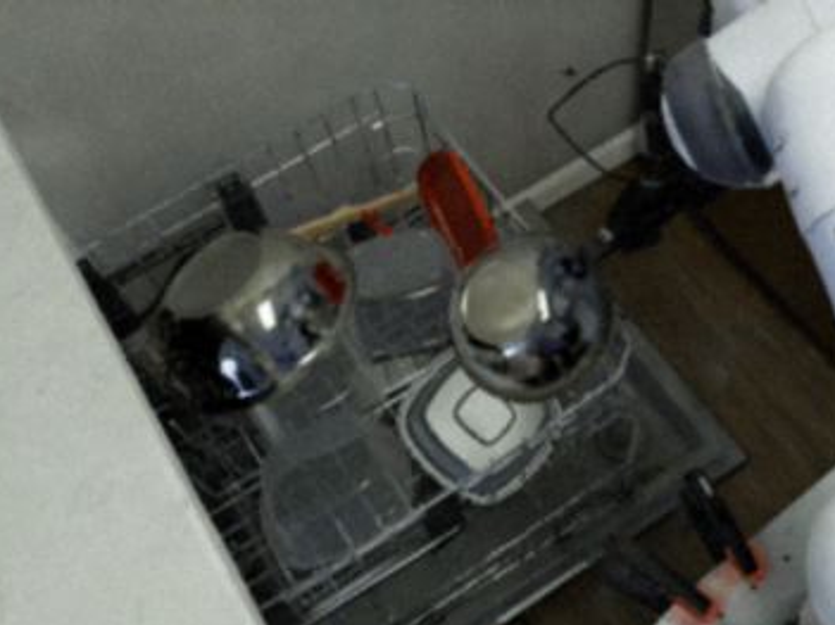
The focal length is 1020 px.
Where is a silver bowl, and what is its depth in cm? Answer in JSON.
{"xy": [503, 336], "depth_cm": 107.7}
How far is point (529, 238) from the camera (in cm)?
112.2
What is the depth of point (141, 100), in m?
1.271
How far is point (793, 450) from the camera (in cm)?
174.5
